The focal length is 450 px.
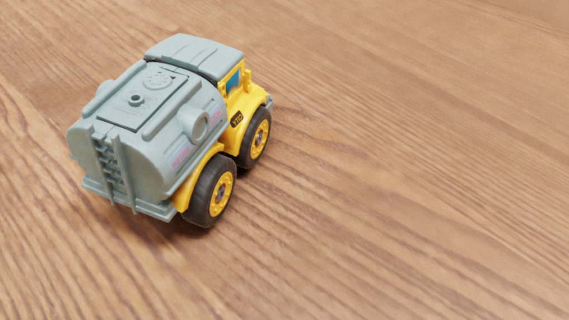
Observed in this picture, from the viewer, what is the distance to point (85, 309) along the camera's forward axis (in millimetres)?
192

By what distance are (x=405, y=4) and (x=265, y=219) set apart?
26.6cm

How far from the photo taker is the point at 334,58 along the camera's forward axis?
33.1 centimetres

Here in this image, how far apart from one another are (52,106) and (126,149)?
13.9 centimetres

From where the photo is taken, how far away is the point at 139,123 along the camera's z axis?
0.172 m

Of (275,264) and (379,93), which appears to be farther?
(379,93)

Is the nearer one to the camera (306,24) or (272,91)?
(272,91)

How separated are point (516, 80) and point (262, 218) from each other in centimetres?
22.1

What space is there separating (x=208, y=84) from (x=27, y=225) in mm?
111

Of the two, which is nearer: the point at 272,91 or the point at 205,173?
the point at 205,173

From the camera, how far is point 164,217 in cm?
19.0

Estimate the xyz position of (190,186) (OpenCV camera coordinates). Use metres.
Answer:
(-0.040, 0.011, 0.193)

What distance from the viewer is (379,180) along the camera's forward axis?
249 millimetres

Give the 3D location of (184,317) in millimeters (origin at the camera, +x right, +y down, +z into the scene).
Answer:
(-41, 65, 191)

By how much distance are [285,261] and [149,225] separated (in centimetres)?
6.8

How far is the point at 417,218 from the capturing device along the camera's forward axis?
0.762ft

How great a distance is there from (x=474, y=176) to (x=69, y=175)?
222 millimetres

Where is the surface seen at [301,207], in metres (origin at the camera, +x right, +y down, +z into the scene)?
(0.009, 0.024, 0.234)

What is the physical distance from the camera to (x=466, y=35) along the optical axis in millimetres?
364

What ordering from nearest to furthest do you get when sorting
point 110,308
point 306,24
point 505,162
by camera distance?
point 110,308 < point 505,162 < point 306,24

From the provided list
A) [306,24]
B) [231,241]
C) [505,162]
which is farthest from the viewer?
[306,24]

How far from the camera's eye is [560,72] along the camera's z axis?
1.095ft

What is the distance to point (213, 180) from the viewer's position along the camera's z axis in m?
0.200
